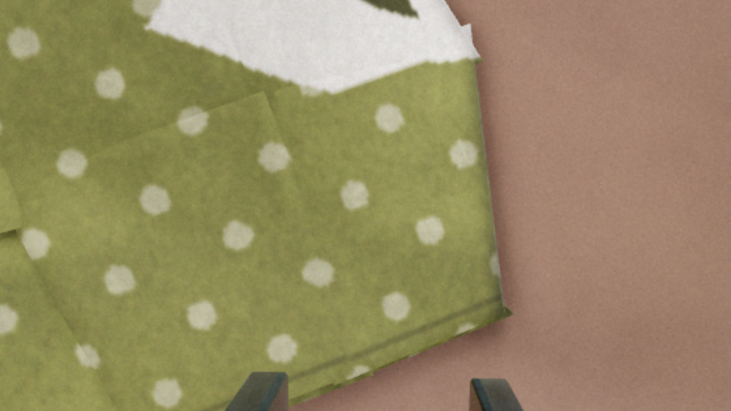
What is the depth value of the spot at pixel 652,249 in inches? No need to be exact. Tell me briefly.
Estimated at 8 inches.
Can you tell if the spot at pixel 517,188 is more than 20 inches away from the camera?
Nope
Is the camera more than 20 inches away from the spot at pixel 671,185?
Nope
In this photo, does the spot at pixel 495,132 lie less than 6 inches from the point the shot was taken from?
Nope
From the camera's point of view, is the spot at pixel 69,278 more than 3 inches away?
Yep
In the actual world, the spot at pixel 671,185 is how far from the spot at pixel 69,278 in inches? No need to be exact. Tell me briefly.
Straight line: 7 inches.
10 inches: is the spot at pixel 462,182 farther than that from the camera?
Nope
